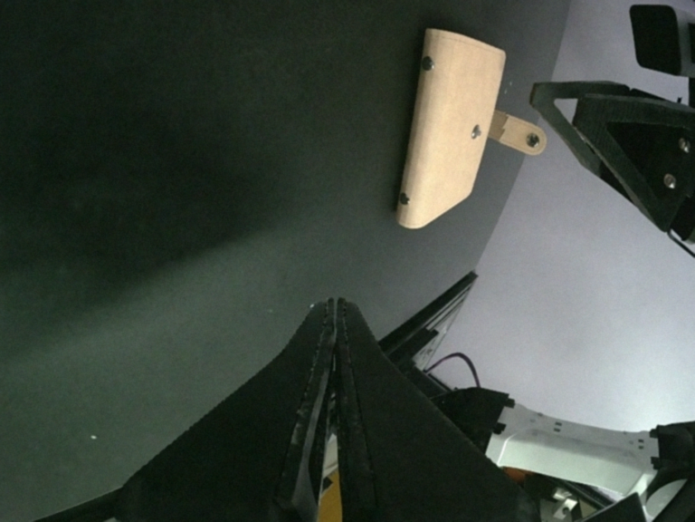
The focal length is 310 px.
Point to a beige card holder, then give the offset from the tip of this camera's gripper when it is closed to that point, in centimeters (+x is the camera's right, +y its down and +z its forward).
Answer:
(437, 185), offset (5.2, -5.9, 5.7)

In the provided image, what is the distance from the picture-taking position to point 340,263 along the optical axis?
0.163 metres

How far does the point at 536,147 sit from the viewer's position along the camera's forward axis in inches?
6.66

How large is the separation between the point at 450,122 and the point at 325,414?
133 millimetres

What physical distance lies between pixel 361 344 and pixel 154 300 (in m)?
0.071

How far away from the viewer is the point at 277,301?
0.139m

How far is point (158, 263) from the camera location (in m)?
0.082

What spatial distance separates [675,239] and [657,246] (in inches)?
12.93

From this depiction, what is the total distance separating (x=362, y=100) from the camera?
4.34 inches

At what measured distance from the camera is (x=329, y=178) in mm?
122

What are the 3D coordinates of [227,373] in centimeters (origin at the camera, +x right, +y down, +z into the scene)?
(-6.0, 5.6, 13.7)

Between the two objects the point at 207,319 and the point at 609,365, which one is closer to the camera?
the point at 207,319

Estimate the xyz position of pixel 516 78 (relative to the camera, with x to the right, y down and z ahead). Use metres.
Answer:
(0.160, -0.173, 0.223)

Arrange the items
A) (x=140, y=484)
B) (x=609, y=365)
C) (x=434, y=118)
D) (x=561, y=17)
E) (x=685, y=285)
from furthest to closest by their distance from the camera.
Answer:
(x=609, y=365), (x=685, y=285), (x=561, y=17), (x=434, y=118), (x=140, y=484)

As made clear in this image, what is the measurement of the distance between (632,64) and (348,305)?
2.017ft

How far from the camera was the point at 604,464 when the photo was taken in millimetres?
174

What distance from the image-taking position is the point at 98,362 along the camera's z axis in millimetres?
77

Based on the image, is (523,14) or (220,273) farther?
(523,14)
